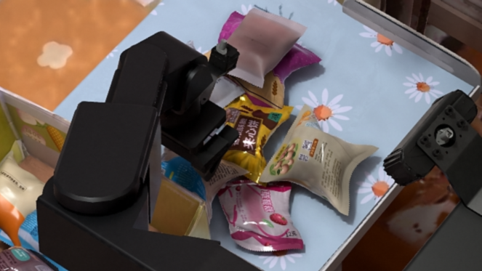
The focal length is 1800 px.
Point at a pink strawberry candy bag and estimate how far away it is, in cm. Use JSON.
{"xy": [260, 206], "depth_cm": 215.2}
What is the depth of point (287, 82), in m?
2.28
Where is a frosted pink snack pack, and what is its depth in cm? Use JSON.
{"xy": [268, 44], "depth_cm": 220.4}
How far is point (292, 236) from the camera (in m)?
2.13
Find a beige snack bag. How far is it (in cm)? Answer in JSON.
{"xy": [323, 170], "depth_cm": 213.4}
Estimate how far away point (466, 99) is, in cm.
156.4
